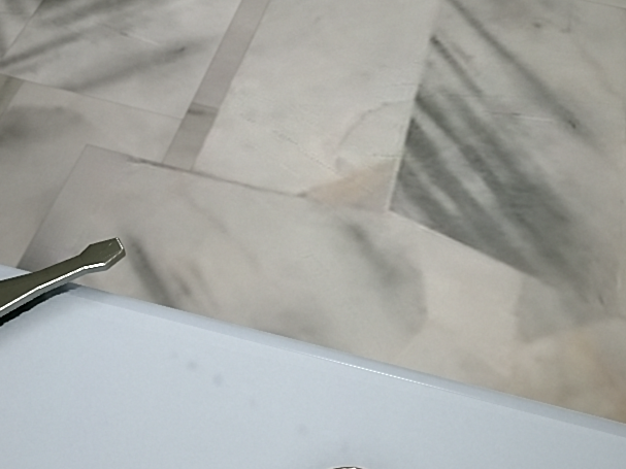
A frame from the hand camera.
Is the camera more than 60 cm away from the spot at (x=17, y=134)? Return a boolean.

True

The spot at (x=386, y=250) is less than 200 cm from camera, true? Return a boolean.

True

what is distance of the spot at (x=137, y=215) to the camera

The depth of the spot at (x=137, y=215) is 105.2 cm.

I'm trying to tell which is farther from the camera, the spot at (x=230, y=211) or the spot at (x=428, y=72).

Of the pair the spot at (x=230, y=211) and the spot at (x=428, y=72), the one farther out is the spot at (x=428, y=72).

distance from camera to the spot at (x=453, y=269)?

The photo places the spot at (x=453, y=269) at a depth of 104.1 cm.

